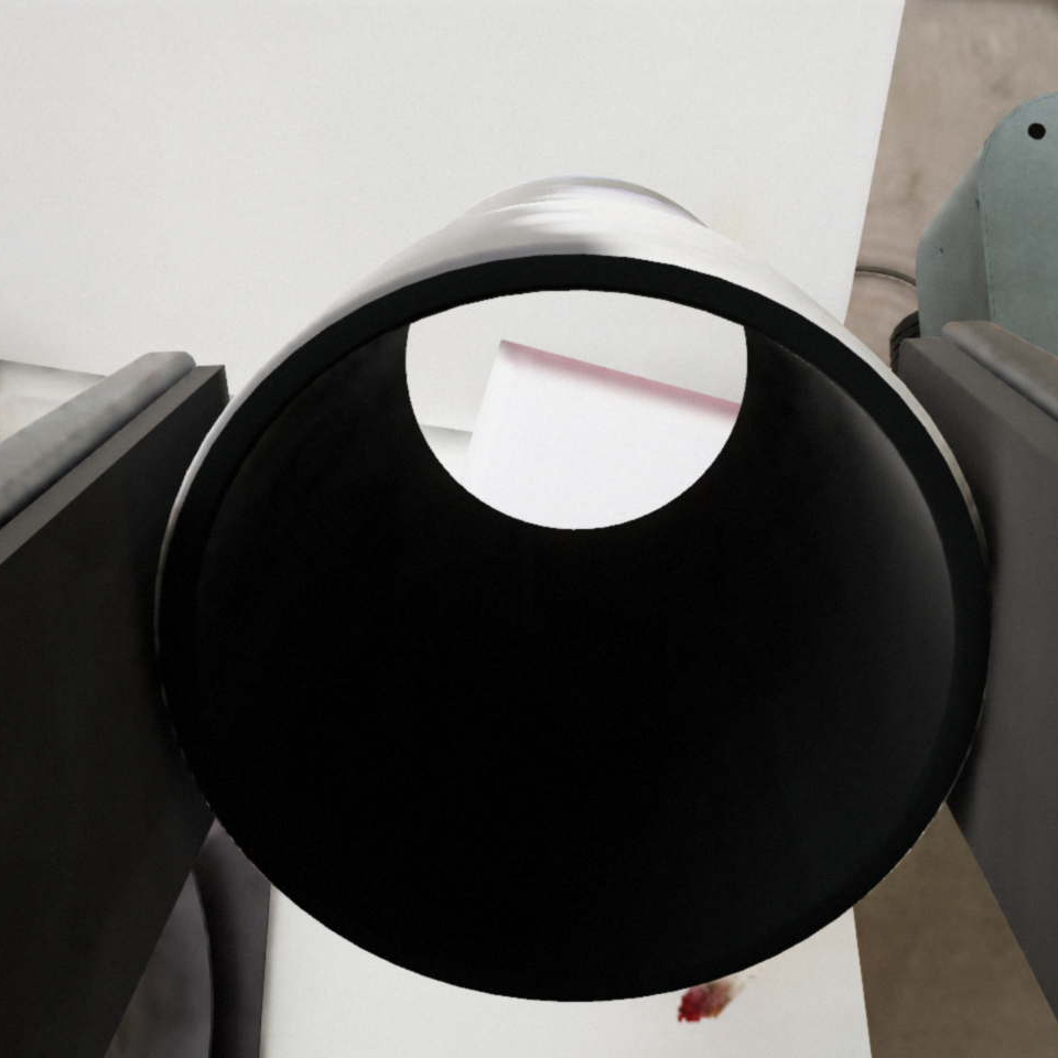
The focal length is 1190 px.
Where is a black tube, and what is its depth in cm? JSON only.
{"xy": [738, 778], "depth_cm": 9.5}
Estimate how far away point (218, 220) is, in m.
0.290
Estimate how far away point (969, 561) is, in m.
0.069
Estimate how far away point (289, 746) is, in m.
0.084
